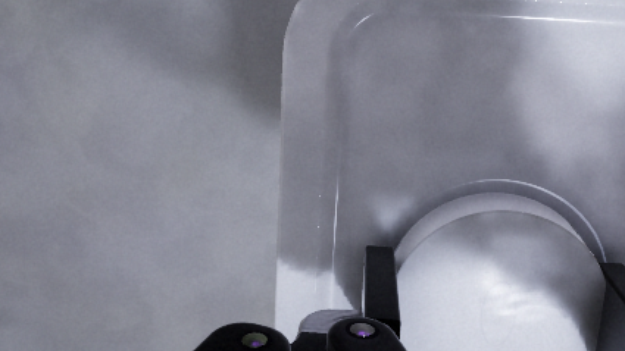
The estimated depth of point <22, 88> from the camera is 41 centimeters.
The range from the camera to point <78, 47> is 39 centimeters.
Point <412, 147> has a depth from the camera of 16 centimeters.
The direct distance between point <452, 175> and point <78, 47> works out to 30 centimeters.
